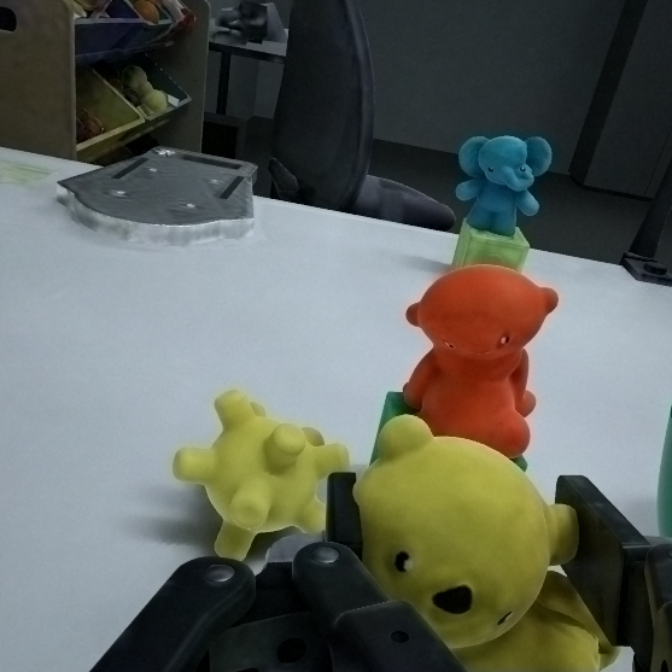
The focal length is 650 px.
Now determine: the yellow spiky toy at (269, 478) or the gray plate at (140, 188), which is farther from the camera?
Answer: gray plate
Tell me which of the orange toy at (479, 329) and point (396, 308) is more distant from the lens.
Answer: point (396, 308)
Farther one, point (648, 548) or the blue elephant toy at (504, 161)?
Answer: blue elephant toy at (504, 161)
Looking at this photo, would you say point (459, 495) is nearer to the camera than point (301, 59)?
Answer: yes
From the camera, how far is point (101, 54), in inches? Number only.
Answer: 53.1
Depth reading at point (94, 379), in inches? Number only.
Answer: 15.2
Where along the depth axis is point (109, 450), counting from the camera, in inches? Number only.
Answer: 13.1
